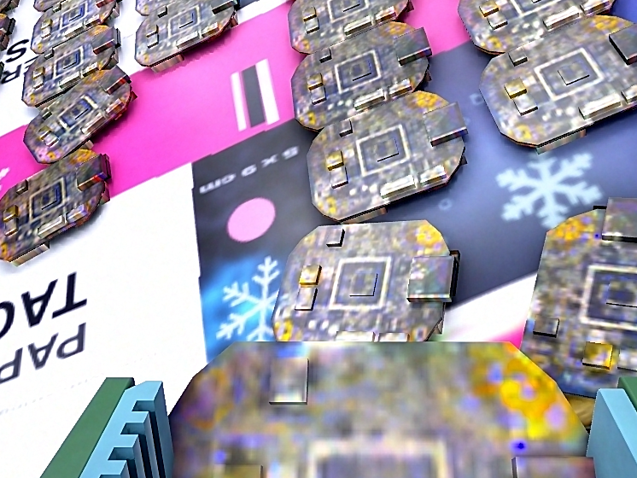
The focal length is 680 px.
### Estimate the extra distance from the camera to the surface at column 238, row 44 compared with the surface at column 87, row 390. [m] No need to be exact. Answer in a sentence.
The surface at column 238, row 44 is farther by 0.09m.

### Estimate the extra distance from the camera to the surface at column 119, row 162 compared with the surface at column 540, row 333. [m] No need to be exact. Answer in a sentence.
The surface at column 119, row 162 is farther by 0.14m.

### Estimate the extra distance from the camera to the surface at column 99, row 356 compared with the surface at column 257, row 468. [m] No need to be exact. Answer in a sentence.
The surface at column 99, row 356 is farther by 0.16m.

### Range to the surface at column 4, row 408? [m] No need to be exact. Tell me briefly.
Looks like 0.25m.

